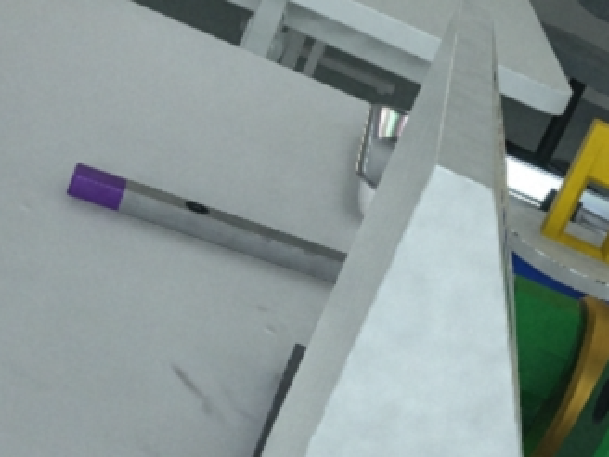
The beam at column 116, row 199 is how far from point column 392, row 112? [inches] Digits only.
11.0
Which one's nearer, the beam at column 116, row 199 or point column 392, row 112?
beam at column 116, row 199
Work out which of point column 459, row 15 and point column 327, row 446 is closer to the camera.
point column 327, row 446
